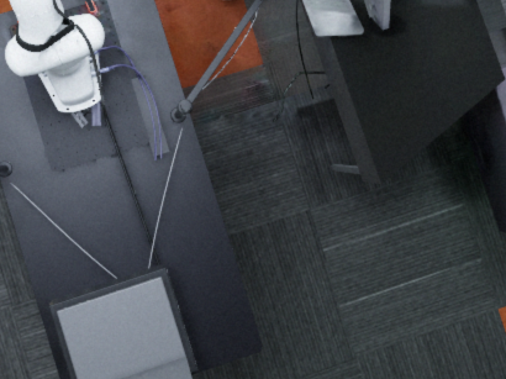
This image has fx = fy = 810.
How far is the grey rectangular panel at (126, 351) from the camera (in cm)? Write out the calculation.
True size ≈ 31.0 cm
Edges: (73, 367), (179, 337)
Size in pixels = √((179 − 73)² + (367 − 337)²) = 110 px
Distance = focal length × true size / size in pixels = 810 × 31.0 / 110 = 228.3 cm
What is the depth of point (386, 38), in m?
2.524
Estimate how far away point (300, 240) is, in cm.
320.5
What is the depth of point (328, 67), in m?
2.651
